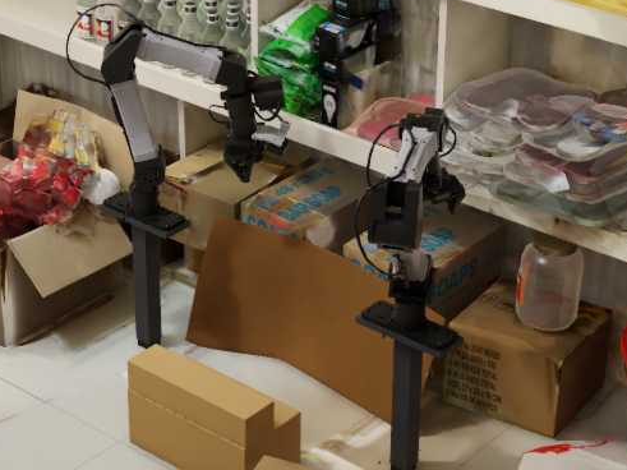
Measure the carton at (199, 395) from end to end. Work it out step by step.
Actual size ~ 34.7 cm
Endpoints: (127, 360), (273, 431)
Size in pixels = sqrt((273 - 127)**2 + (431 - 360)**2) = 162 px
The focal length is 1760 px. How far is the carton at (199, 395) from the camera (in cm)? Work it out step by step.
Depth = focal length * actual size / size in pixels = 1760 * 34.7 / 162 = 377.0 cm
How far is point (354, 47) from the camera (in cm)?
394.8
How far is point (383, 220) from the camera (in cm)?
320.8
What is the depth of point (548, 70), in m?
3.79
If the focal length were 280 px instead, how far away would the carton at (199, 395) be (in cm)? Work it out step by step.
Depth = focal length * actual size / size in pixels = 280 * 34.7 / 162 = 60.0 cm
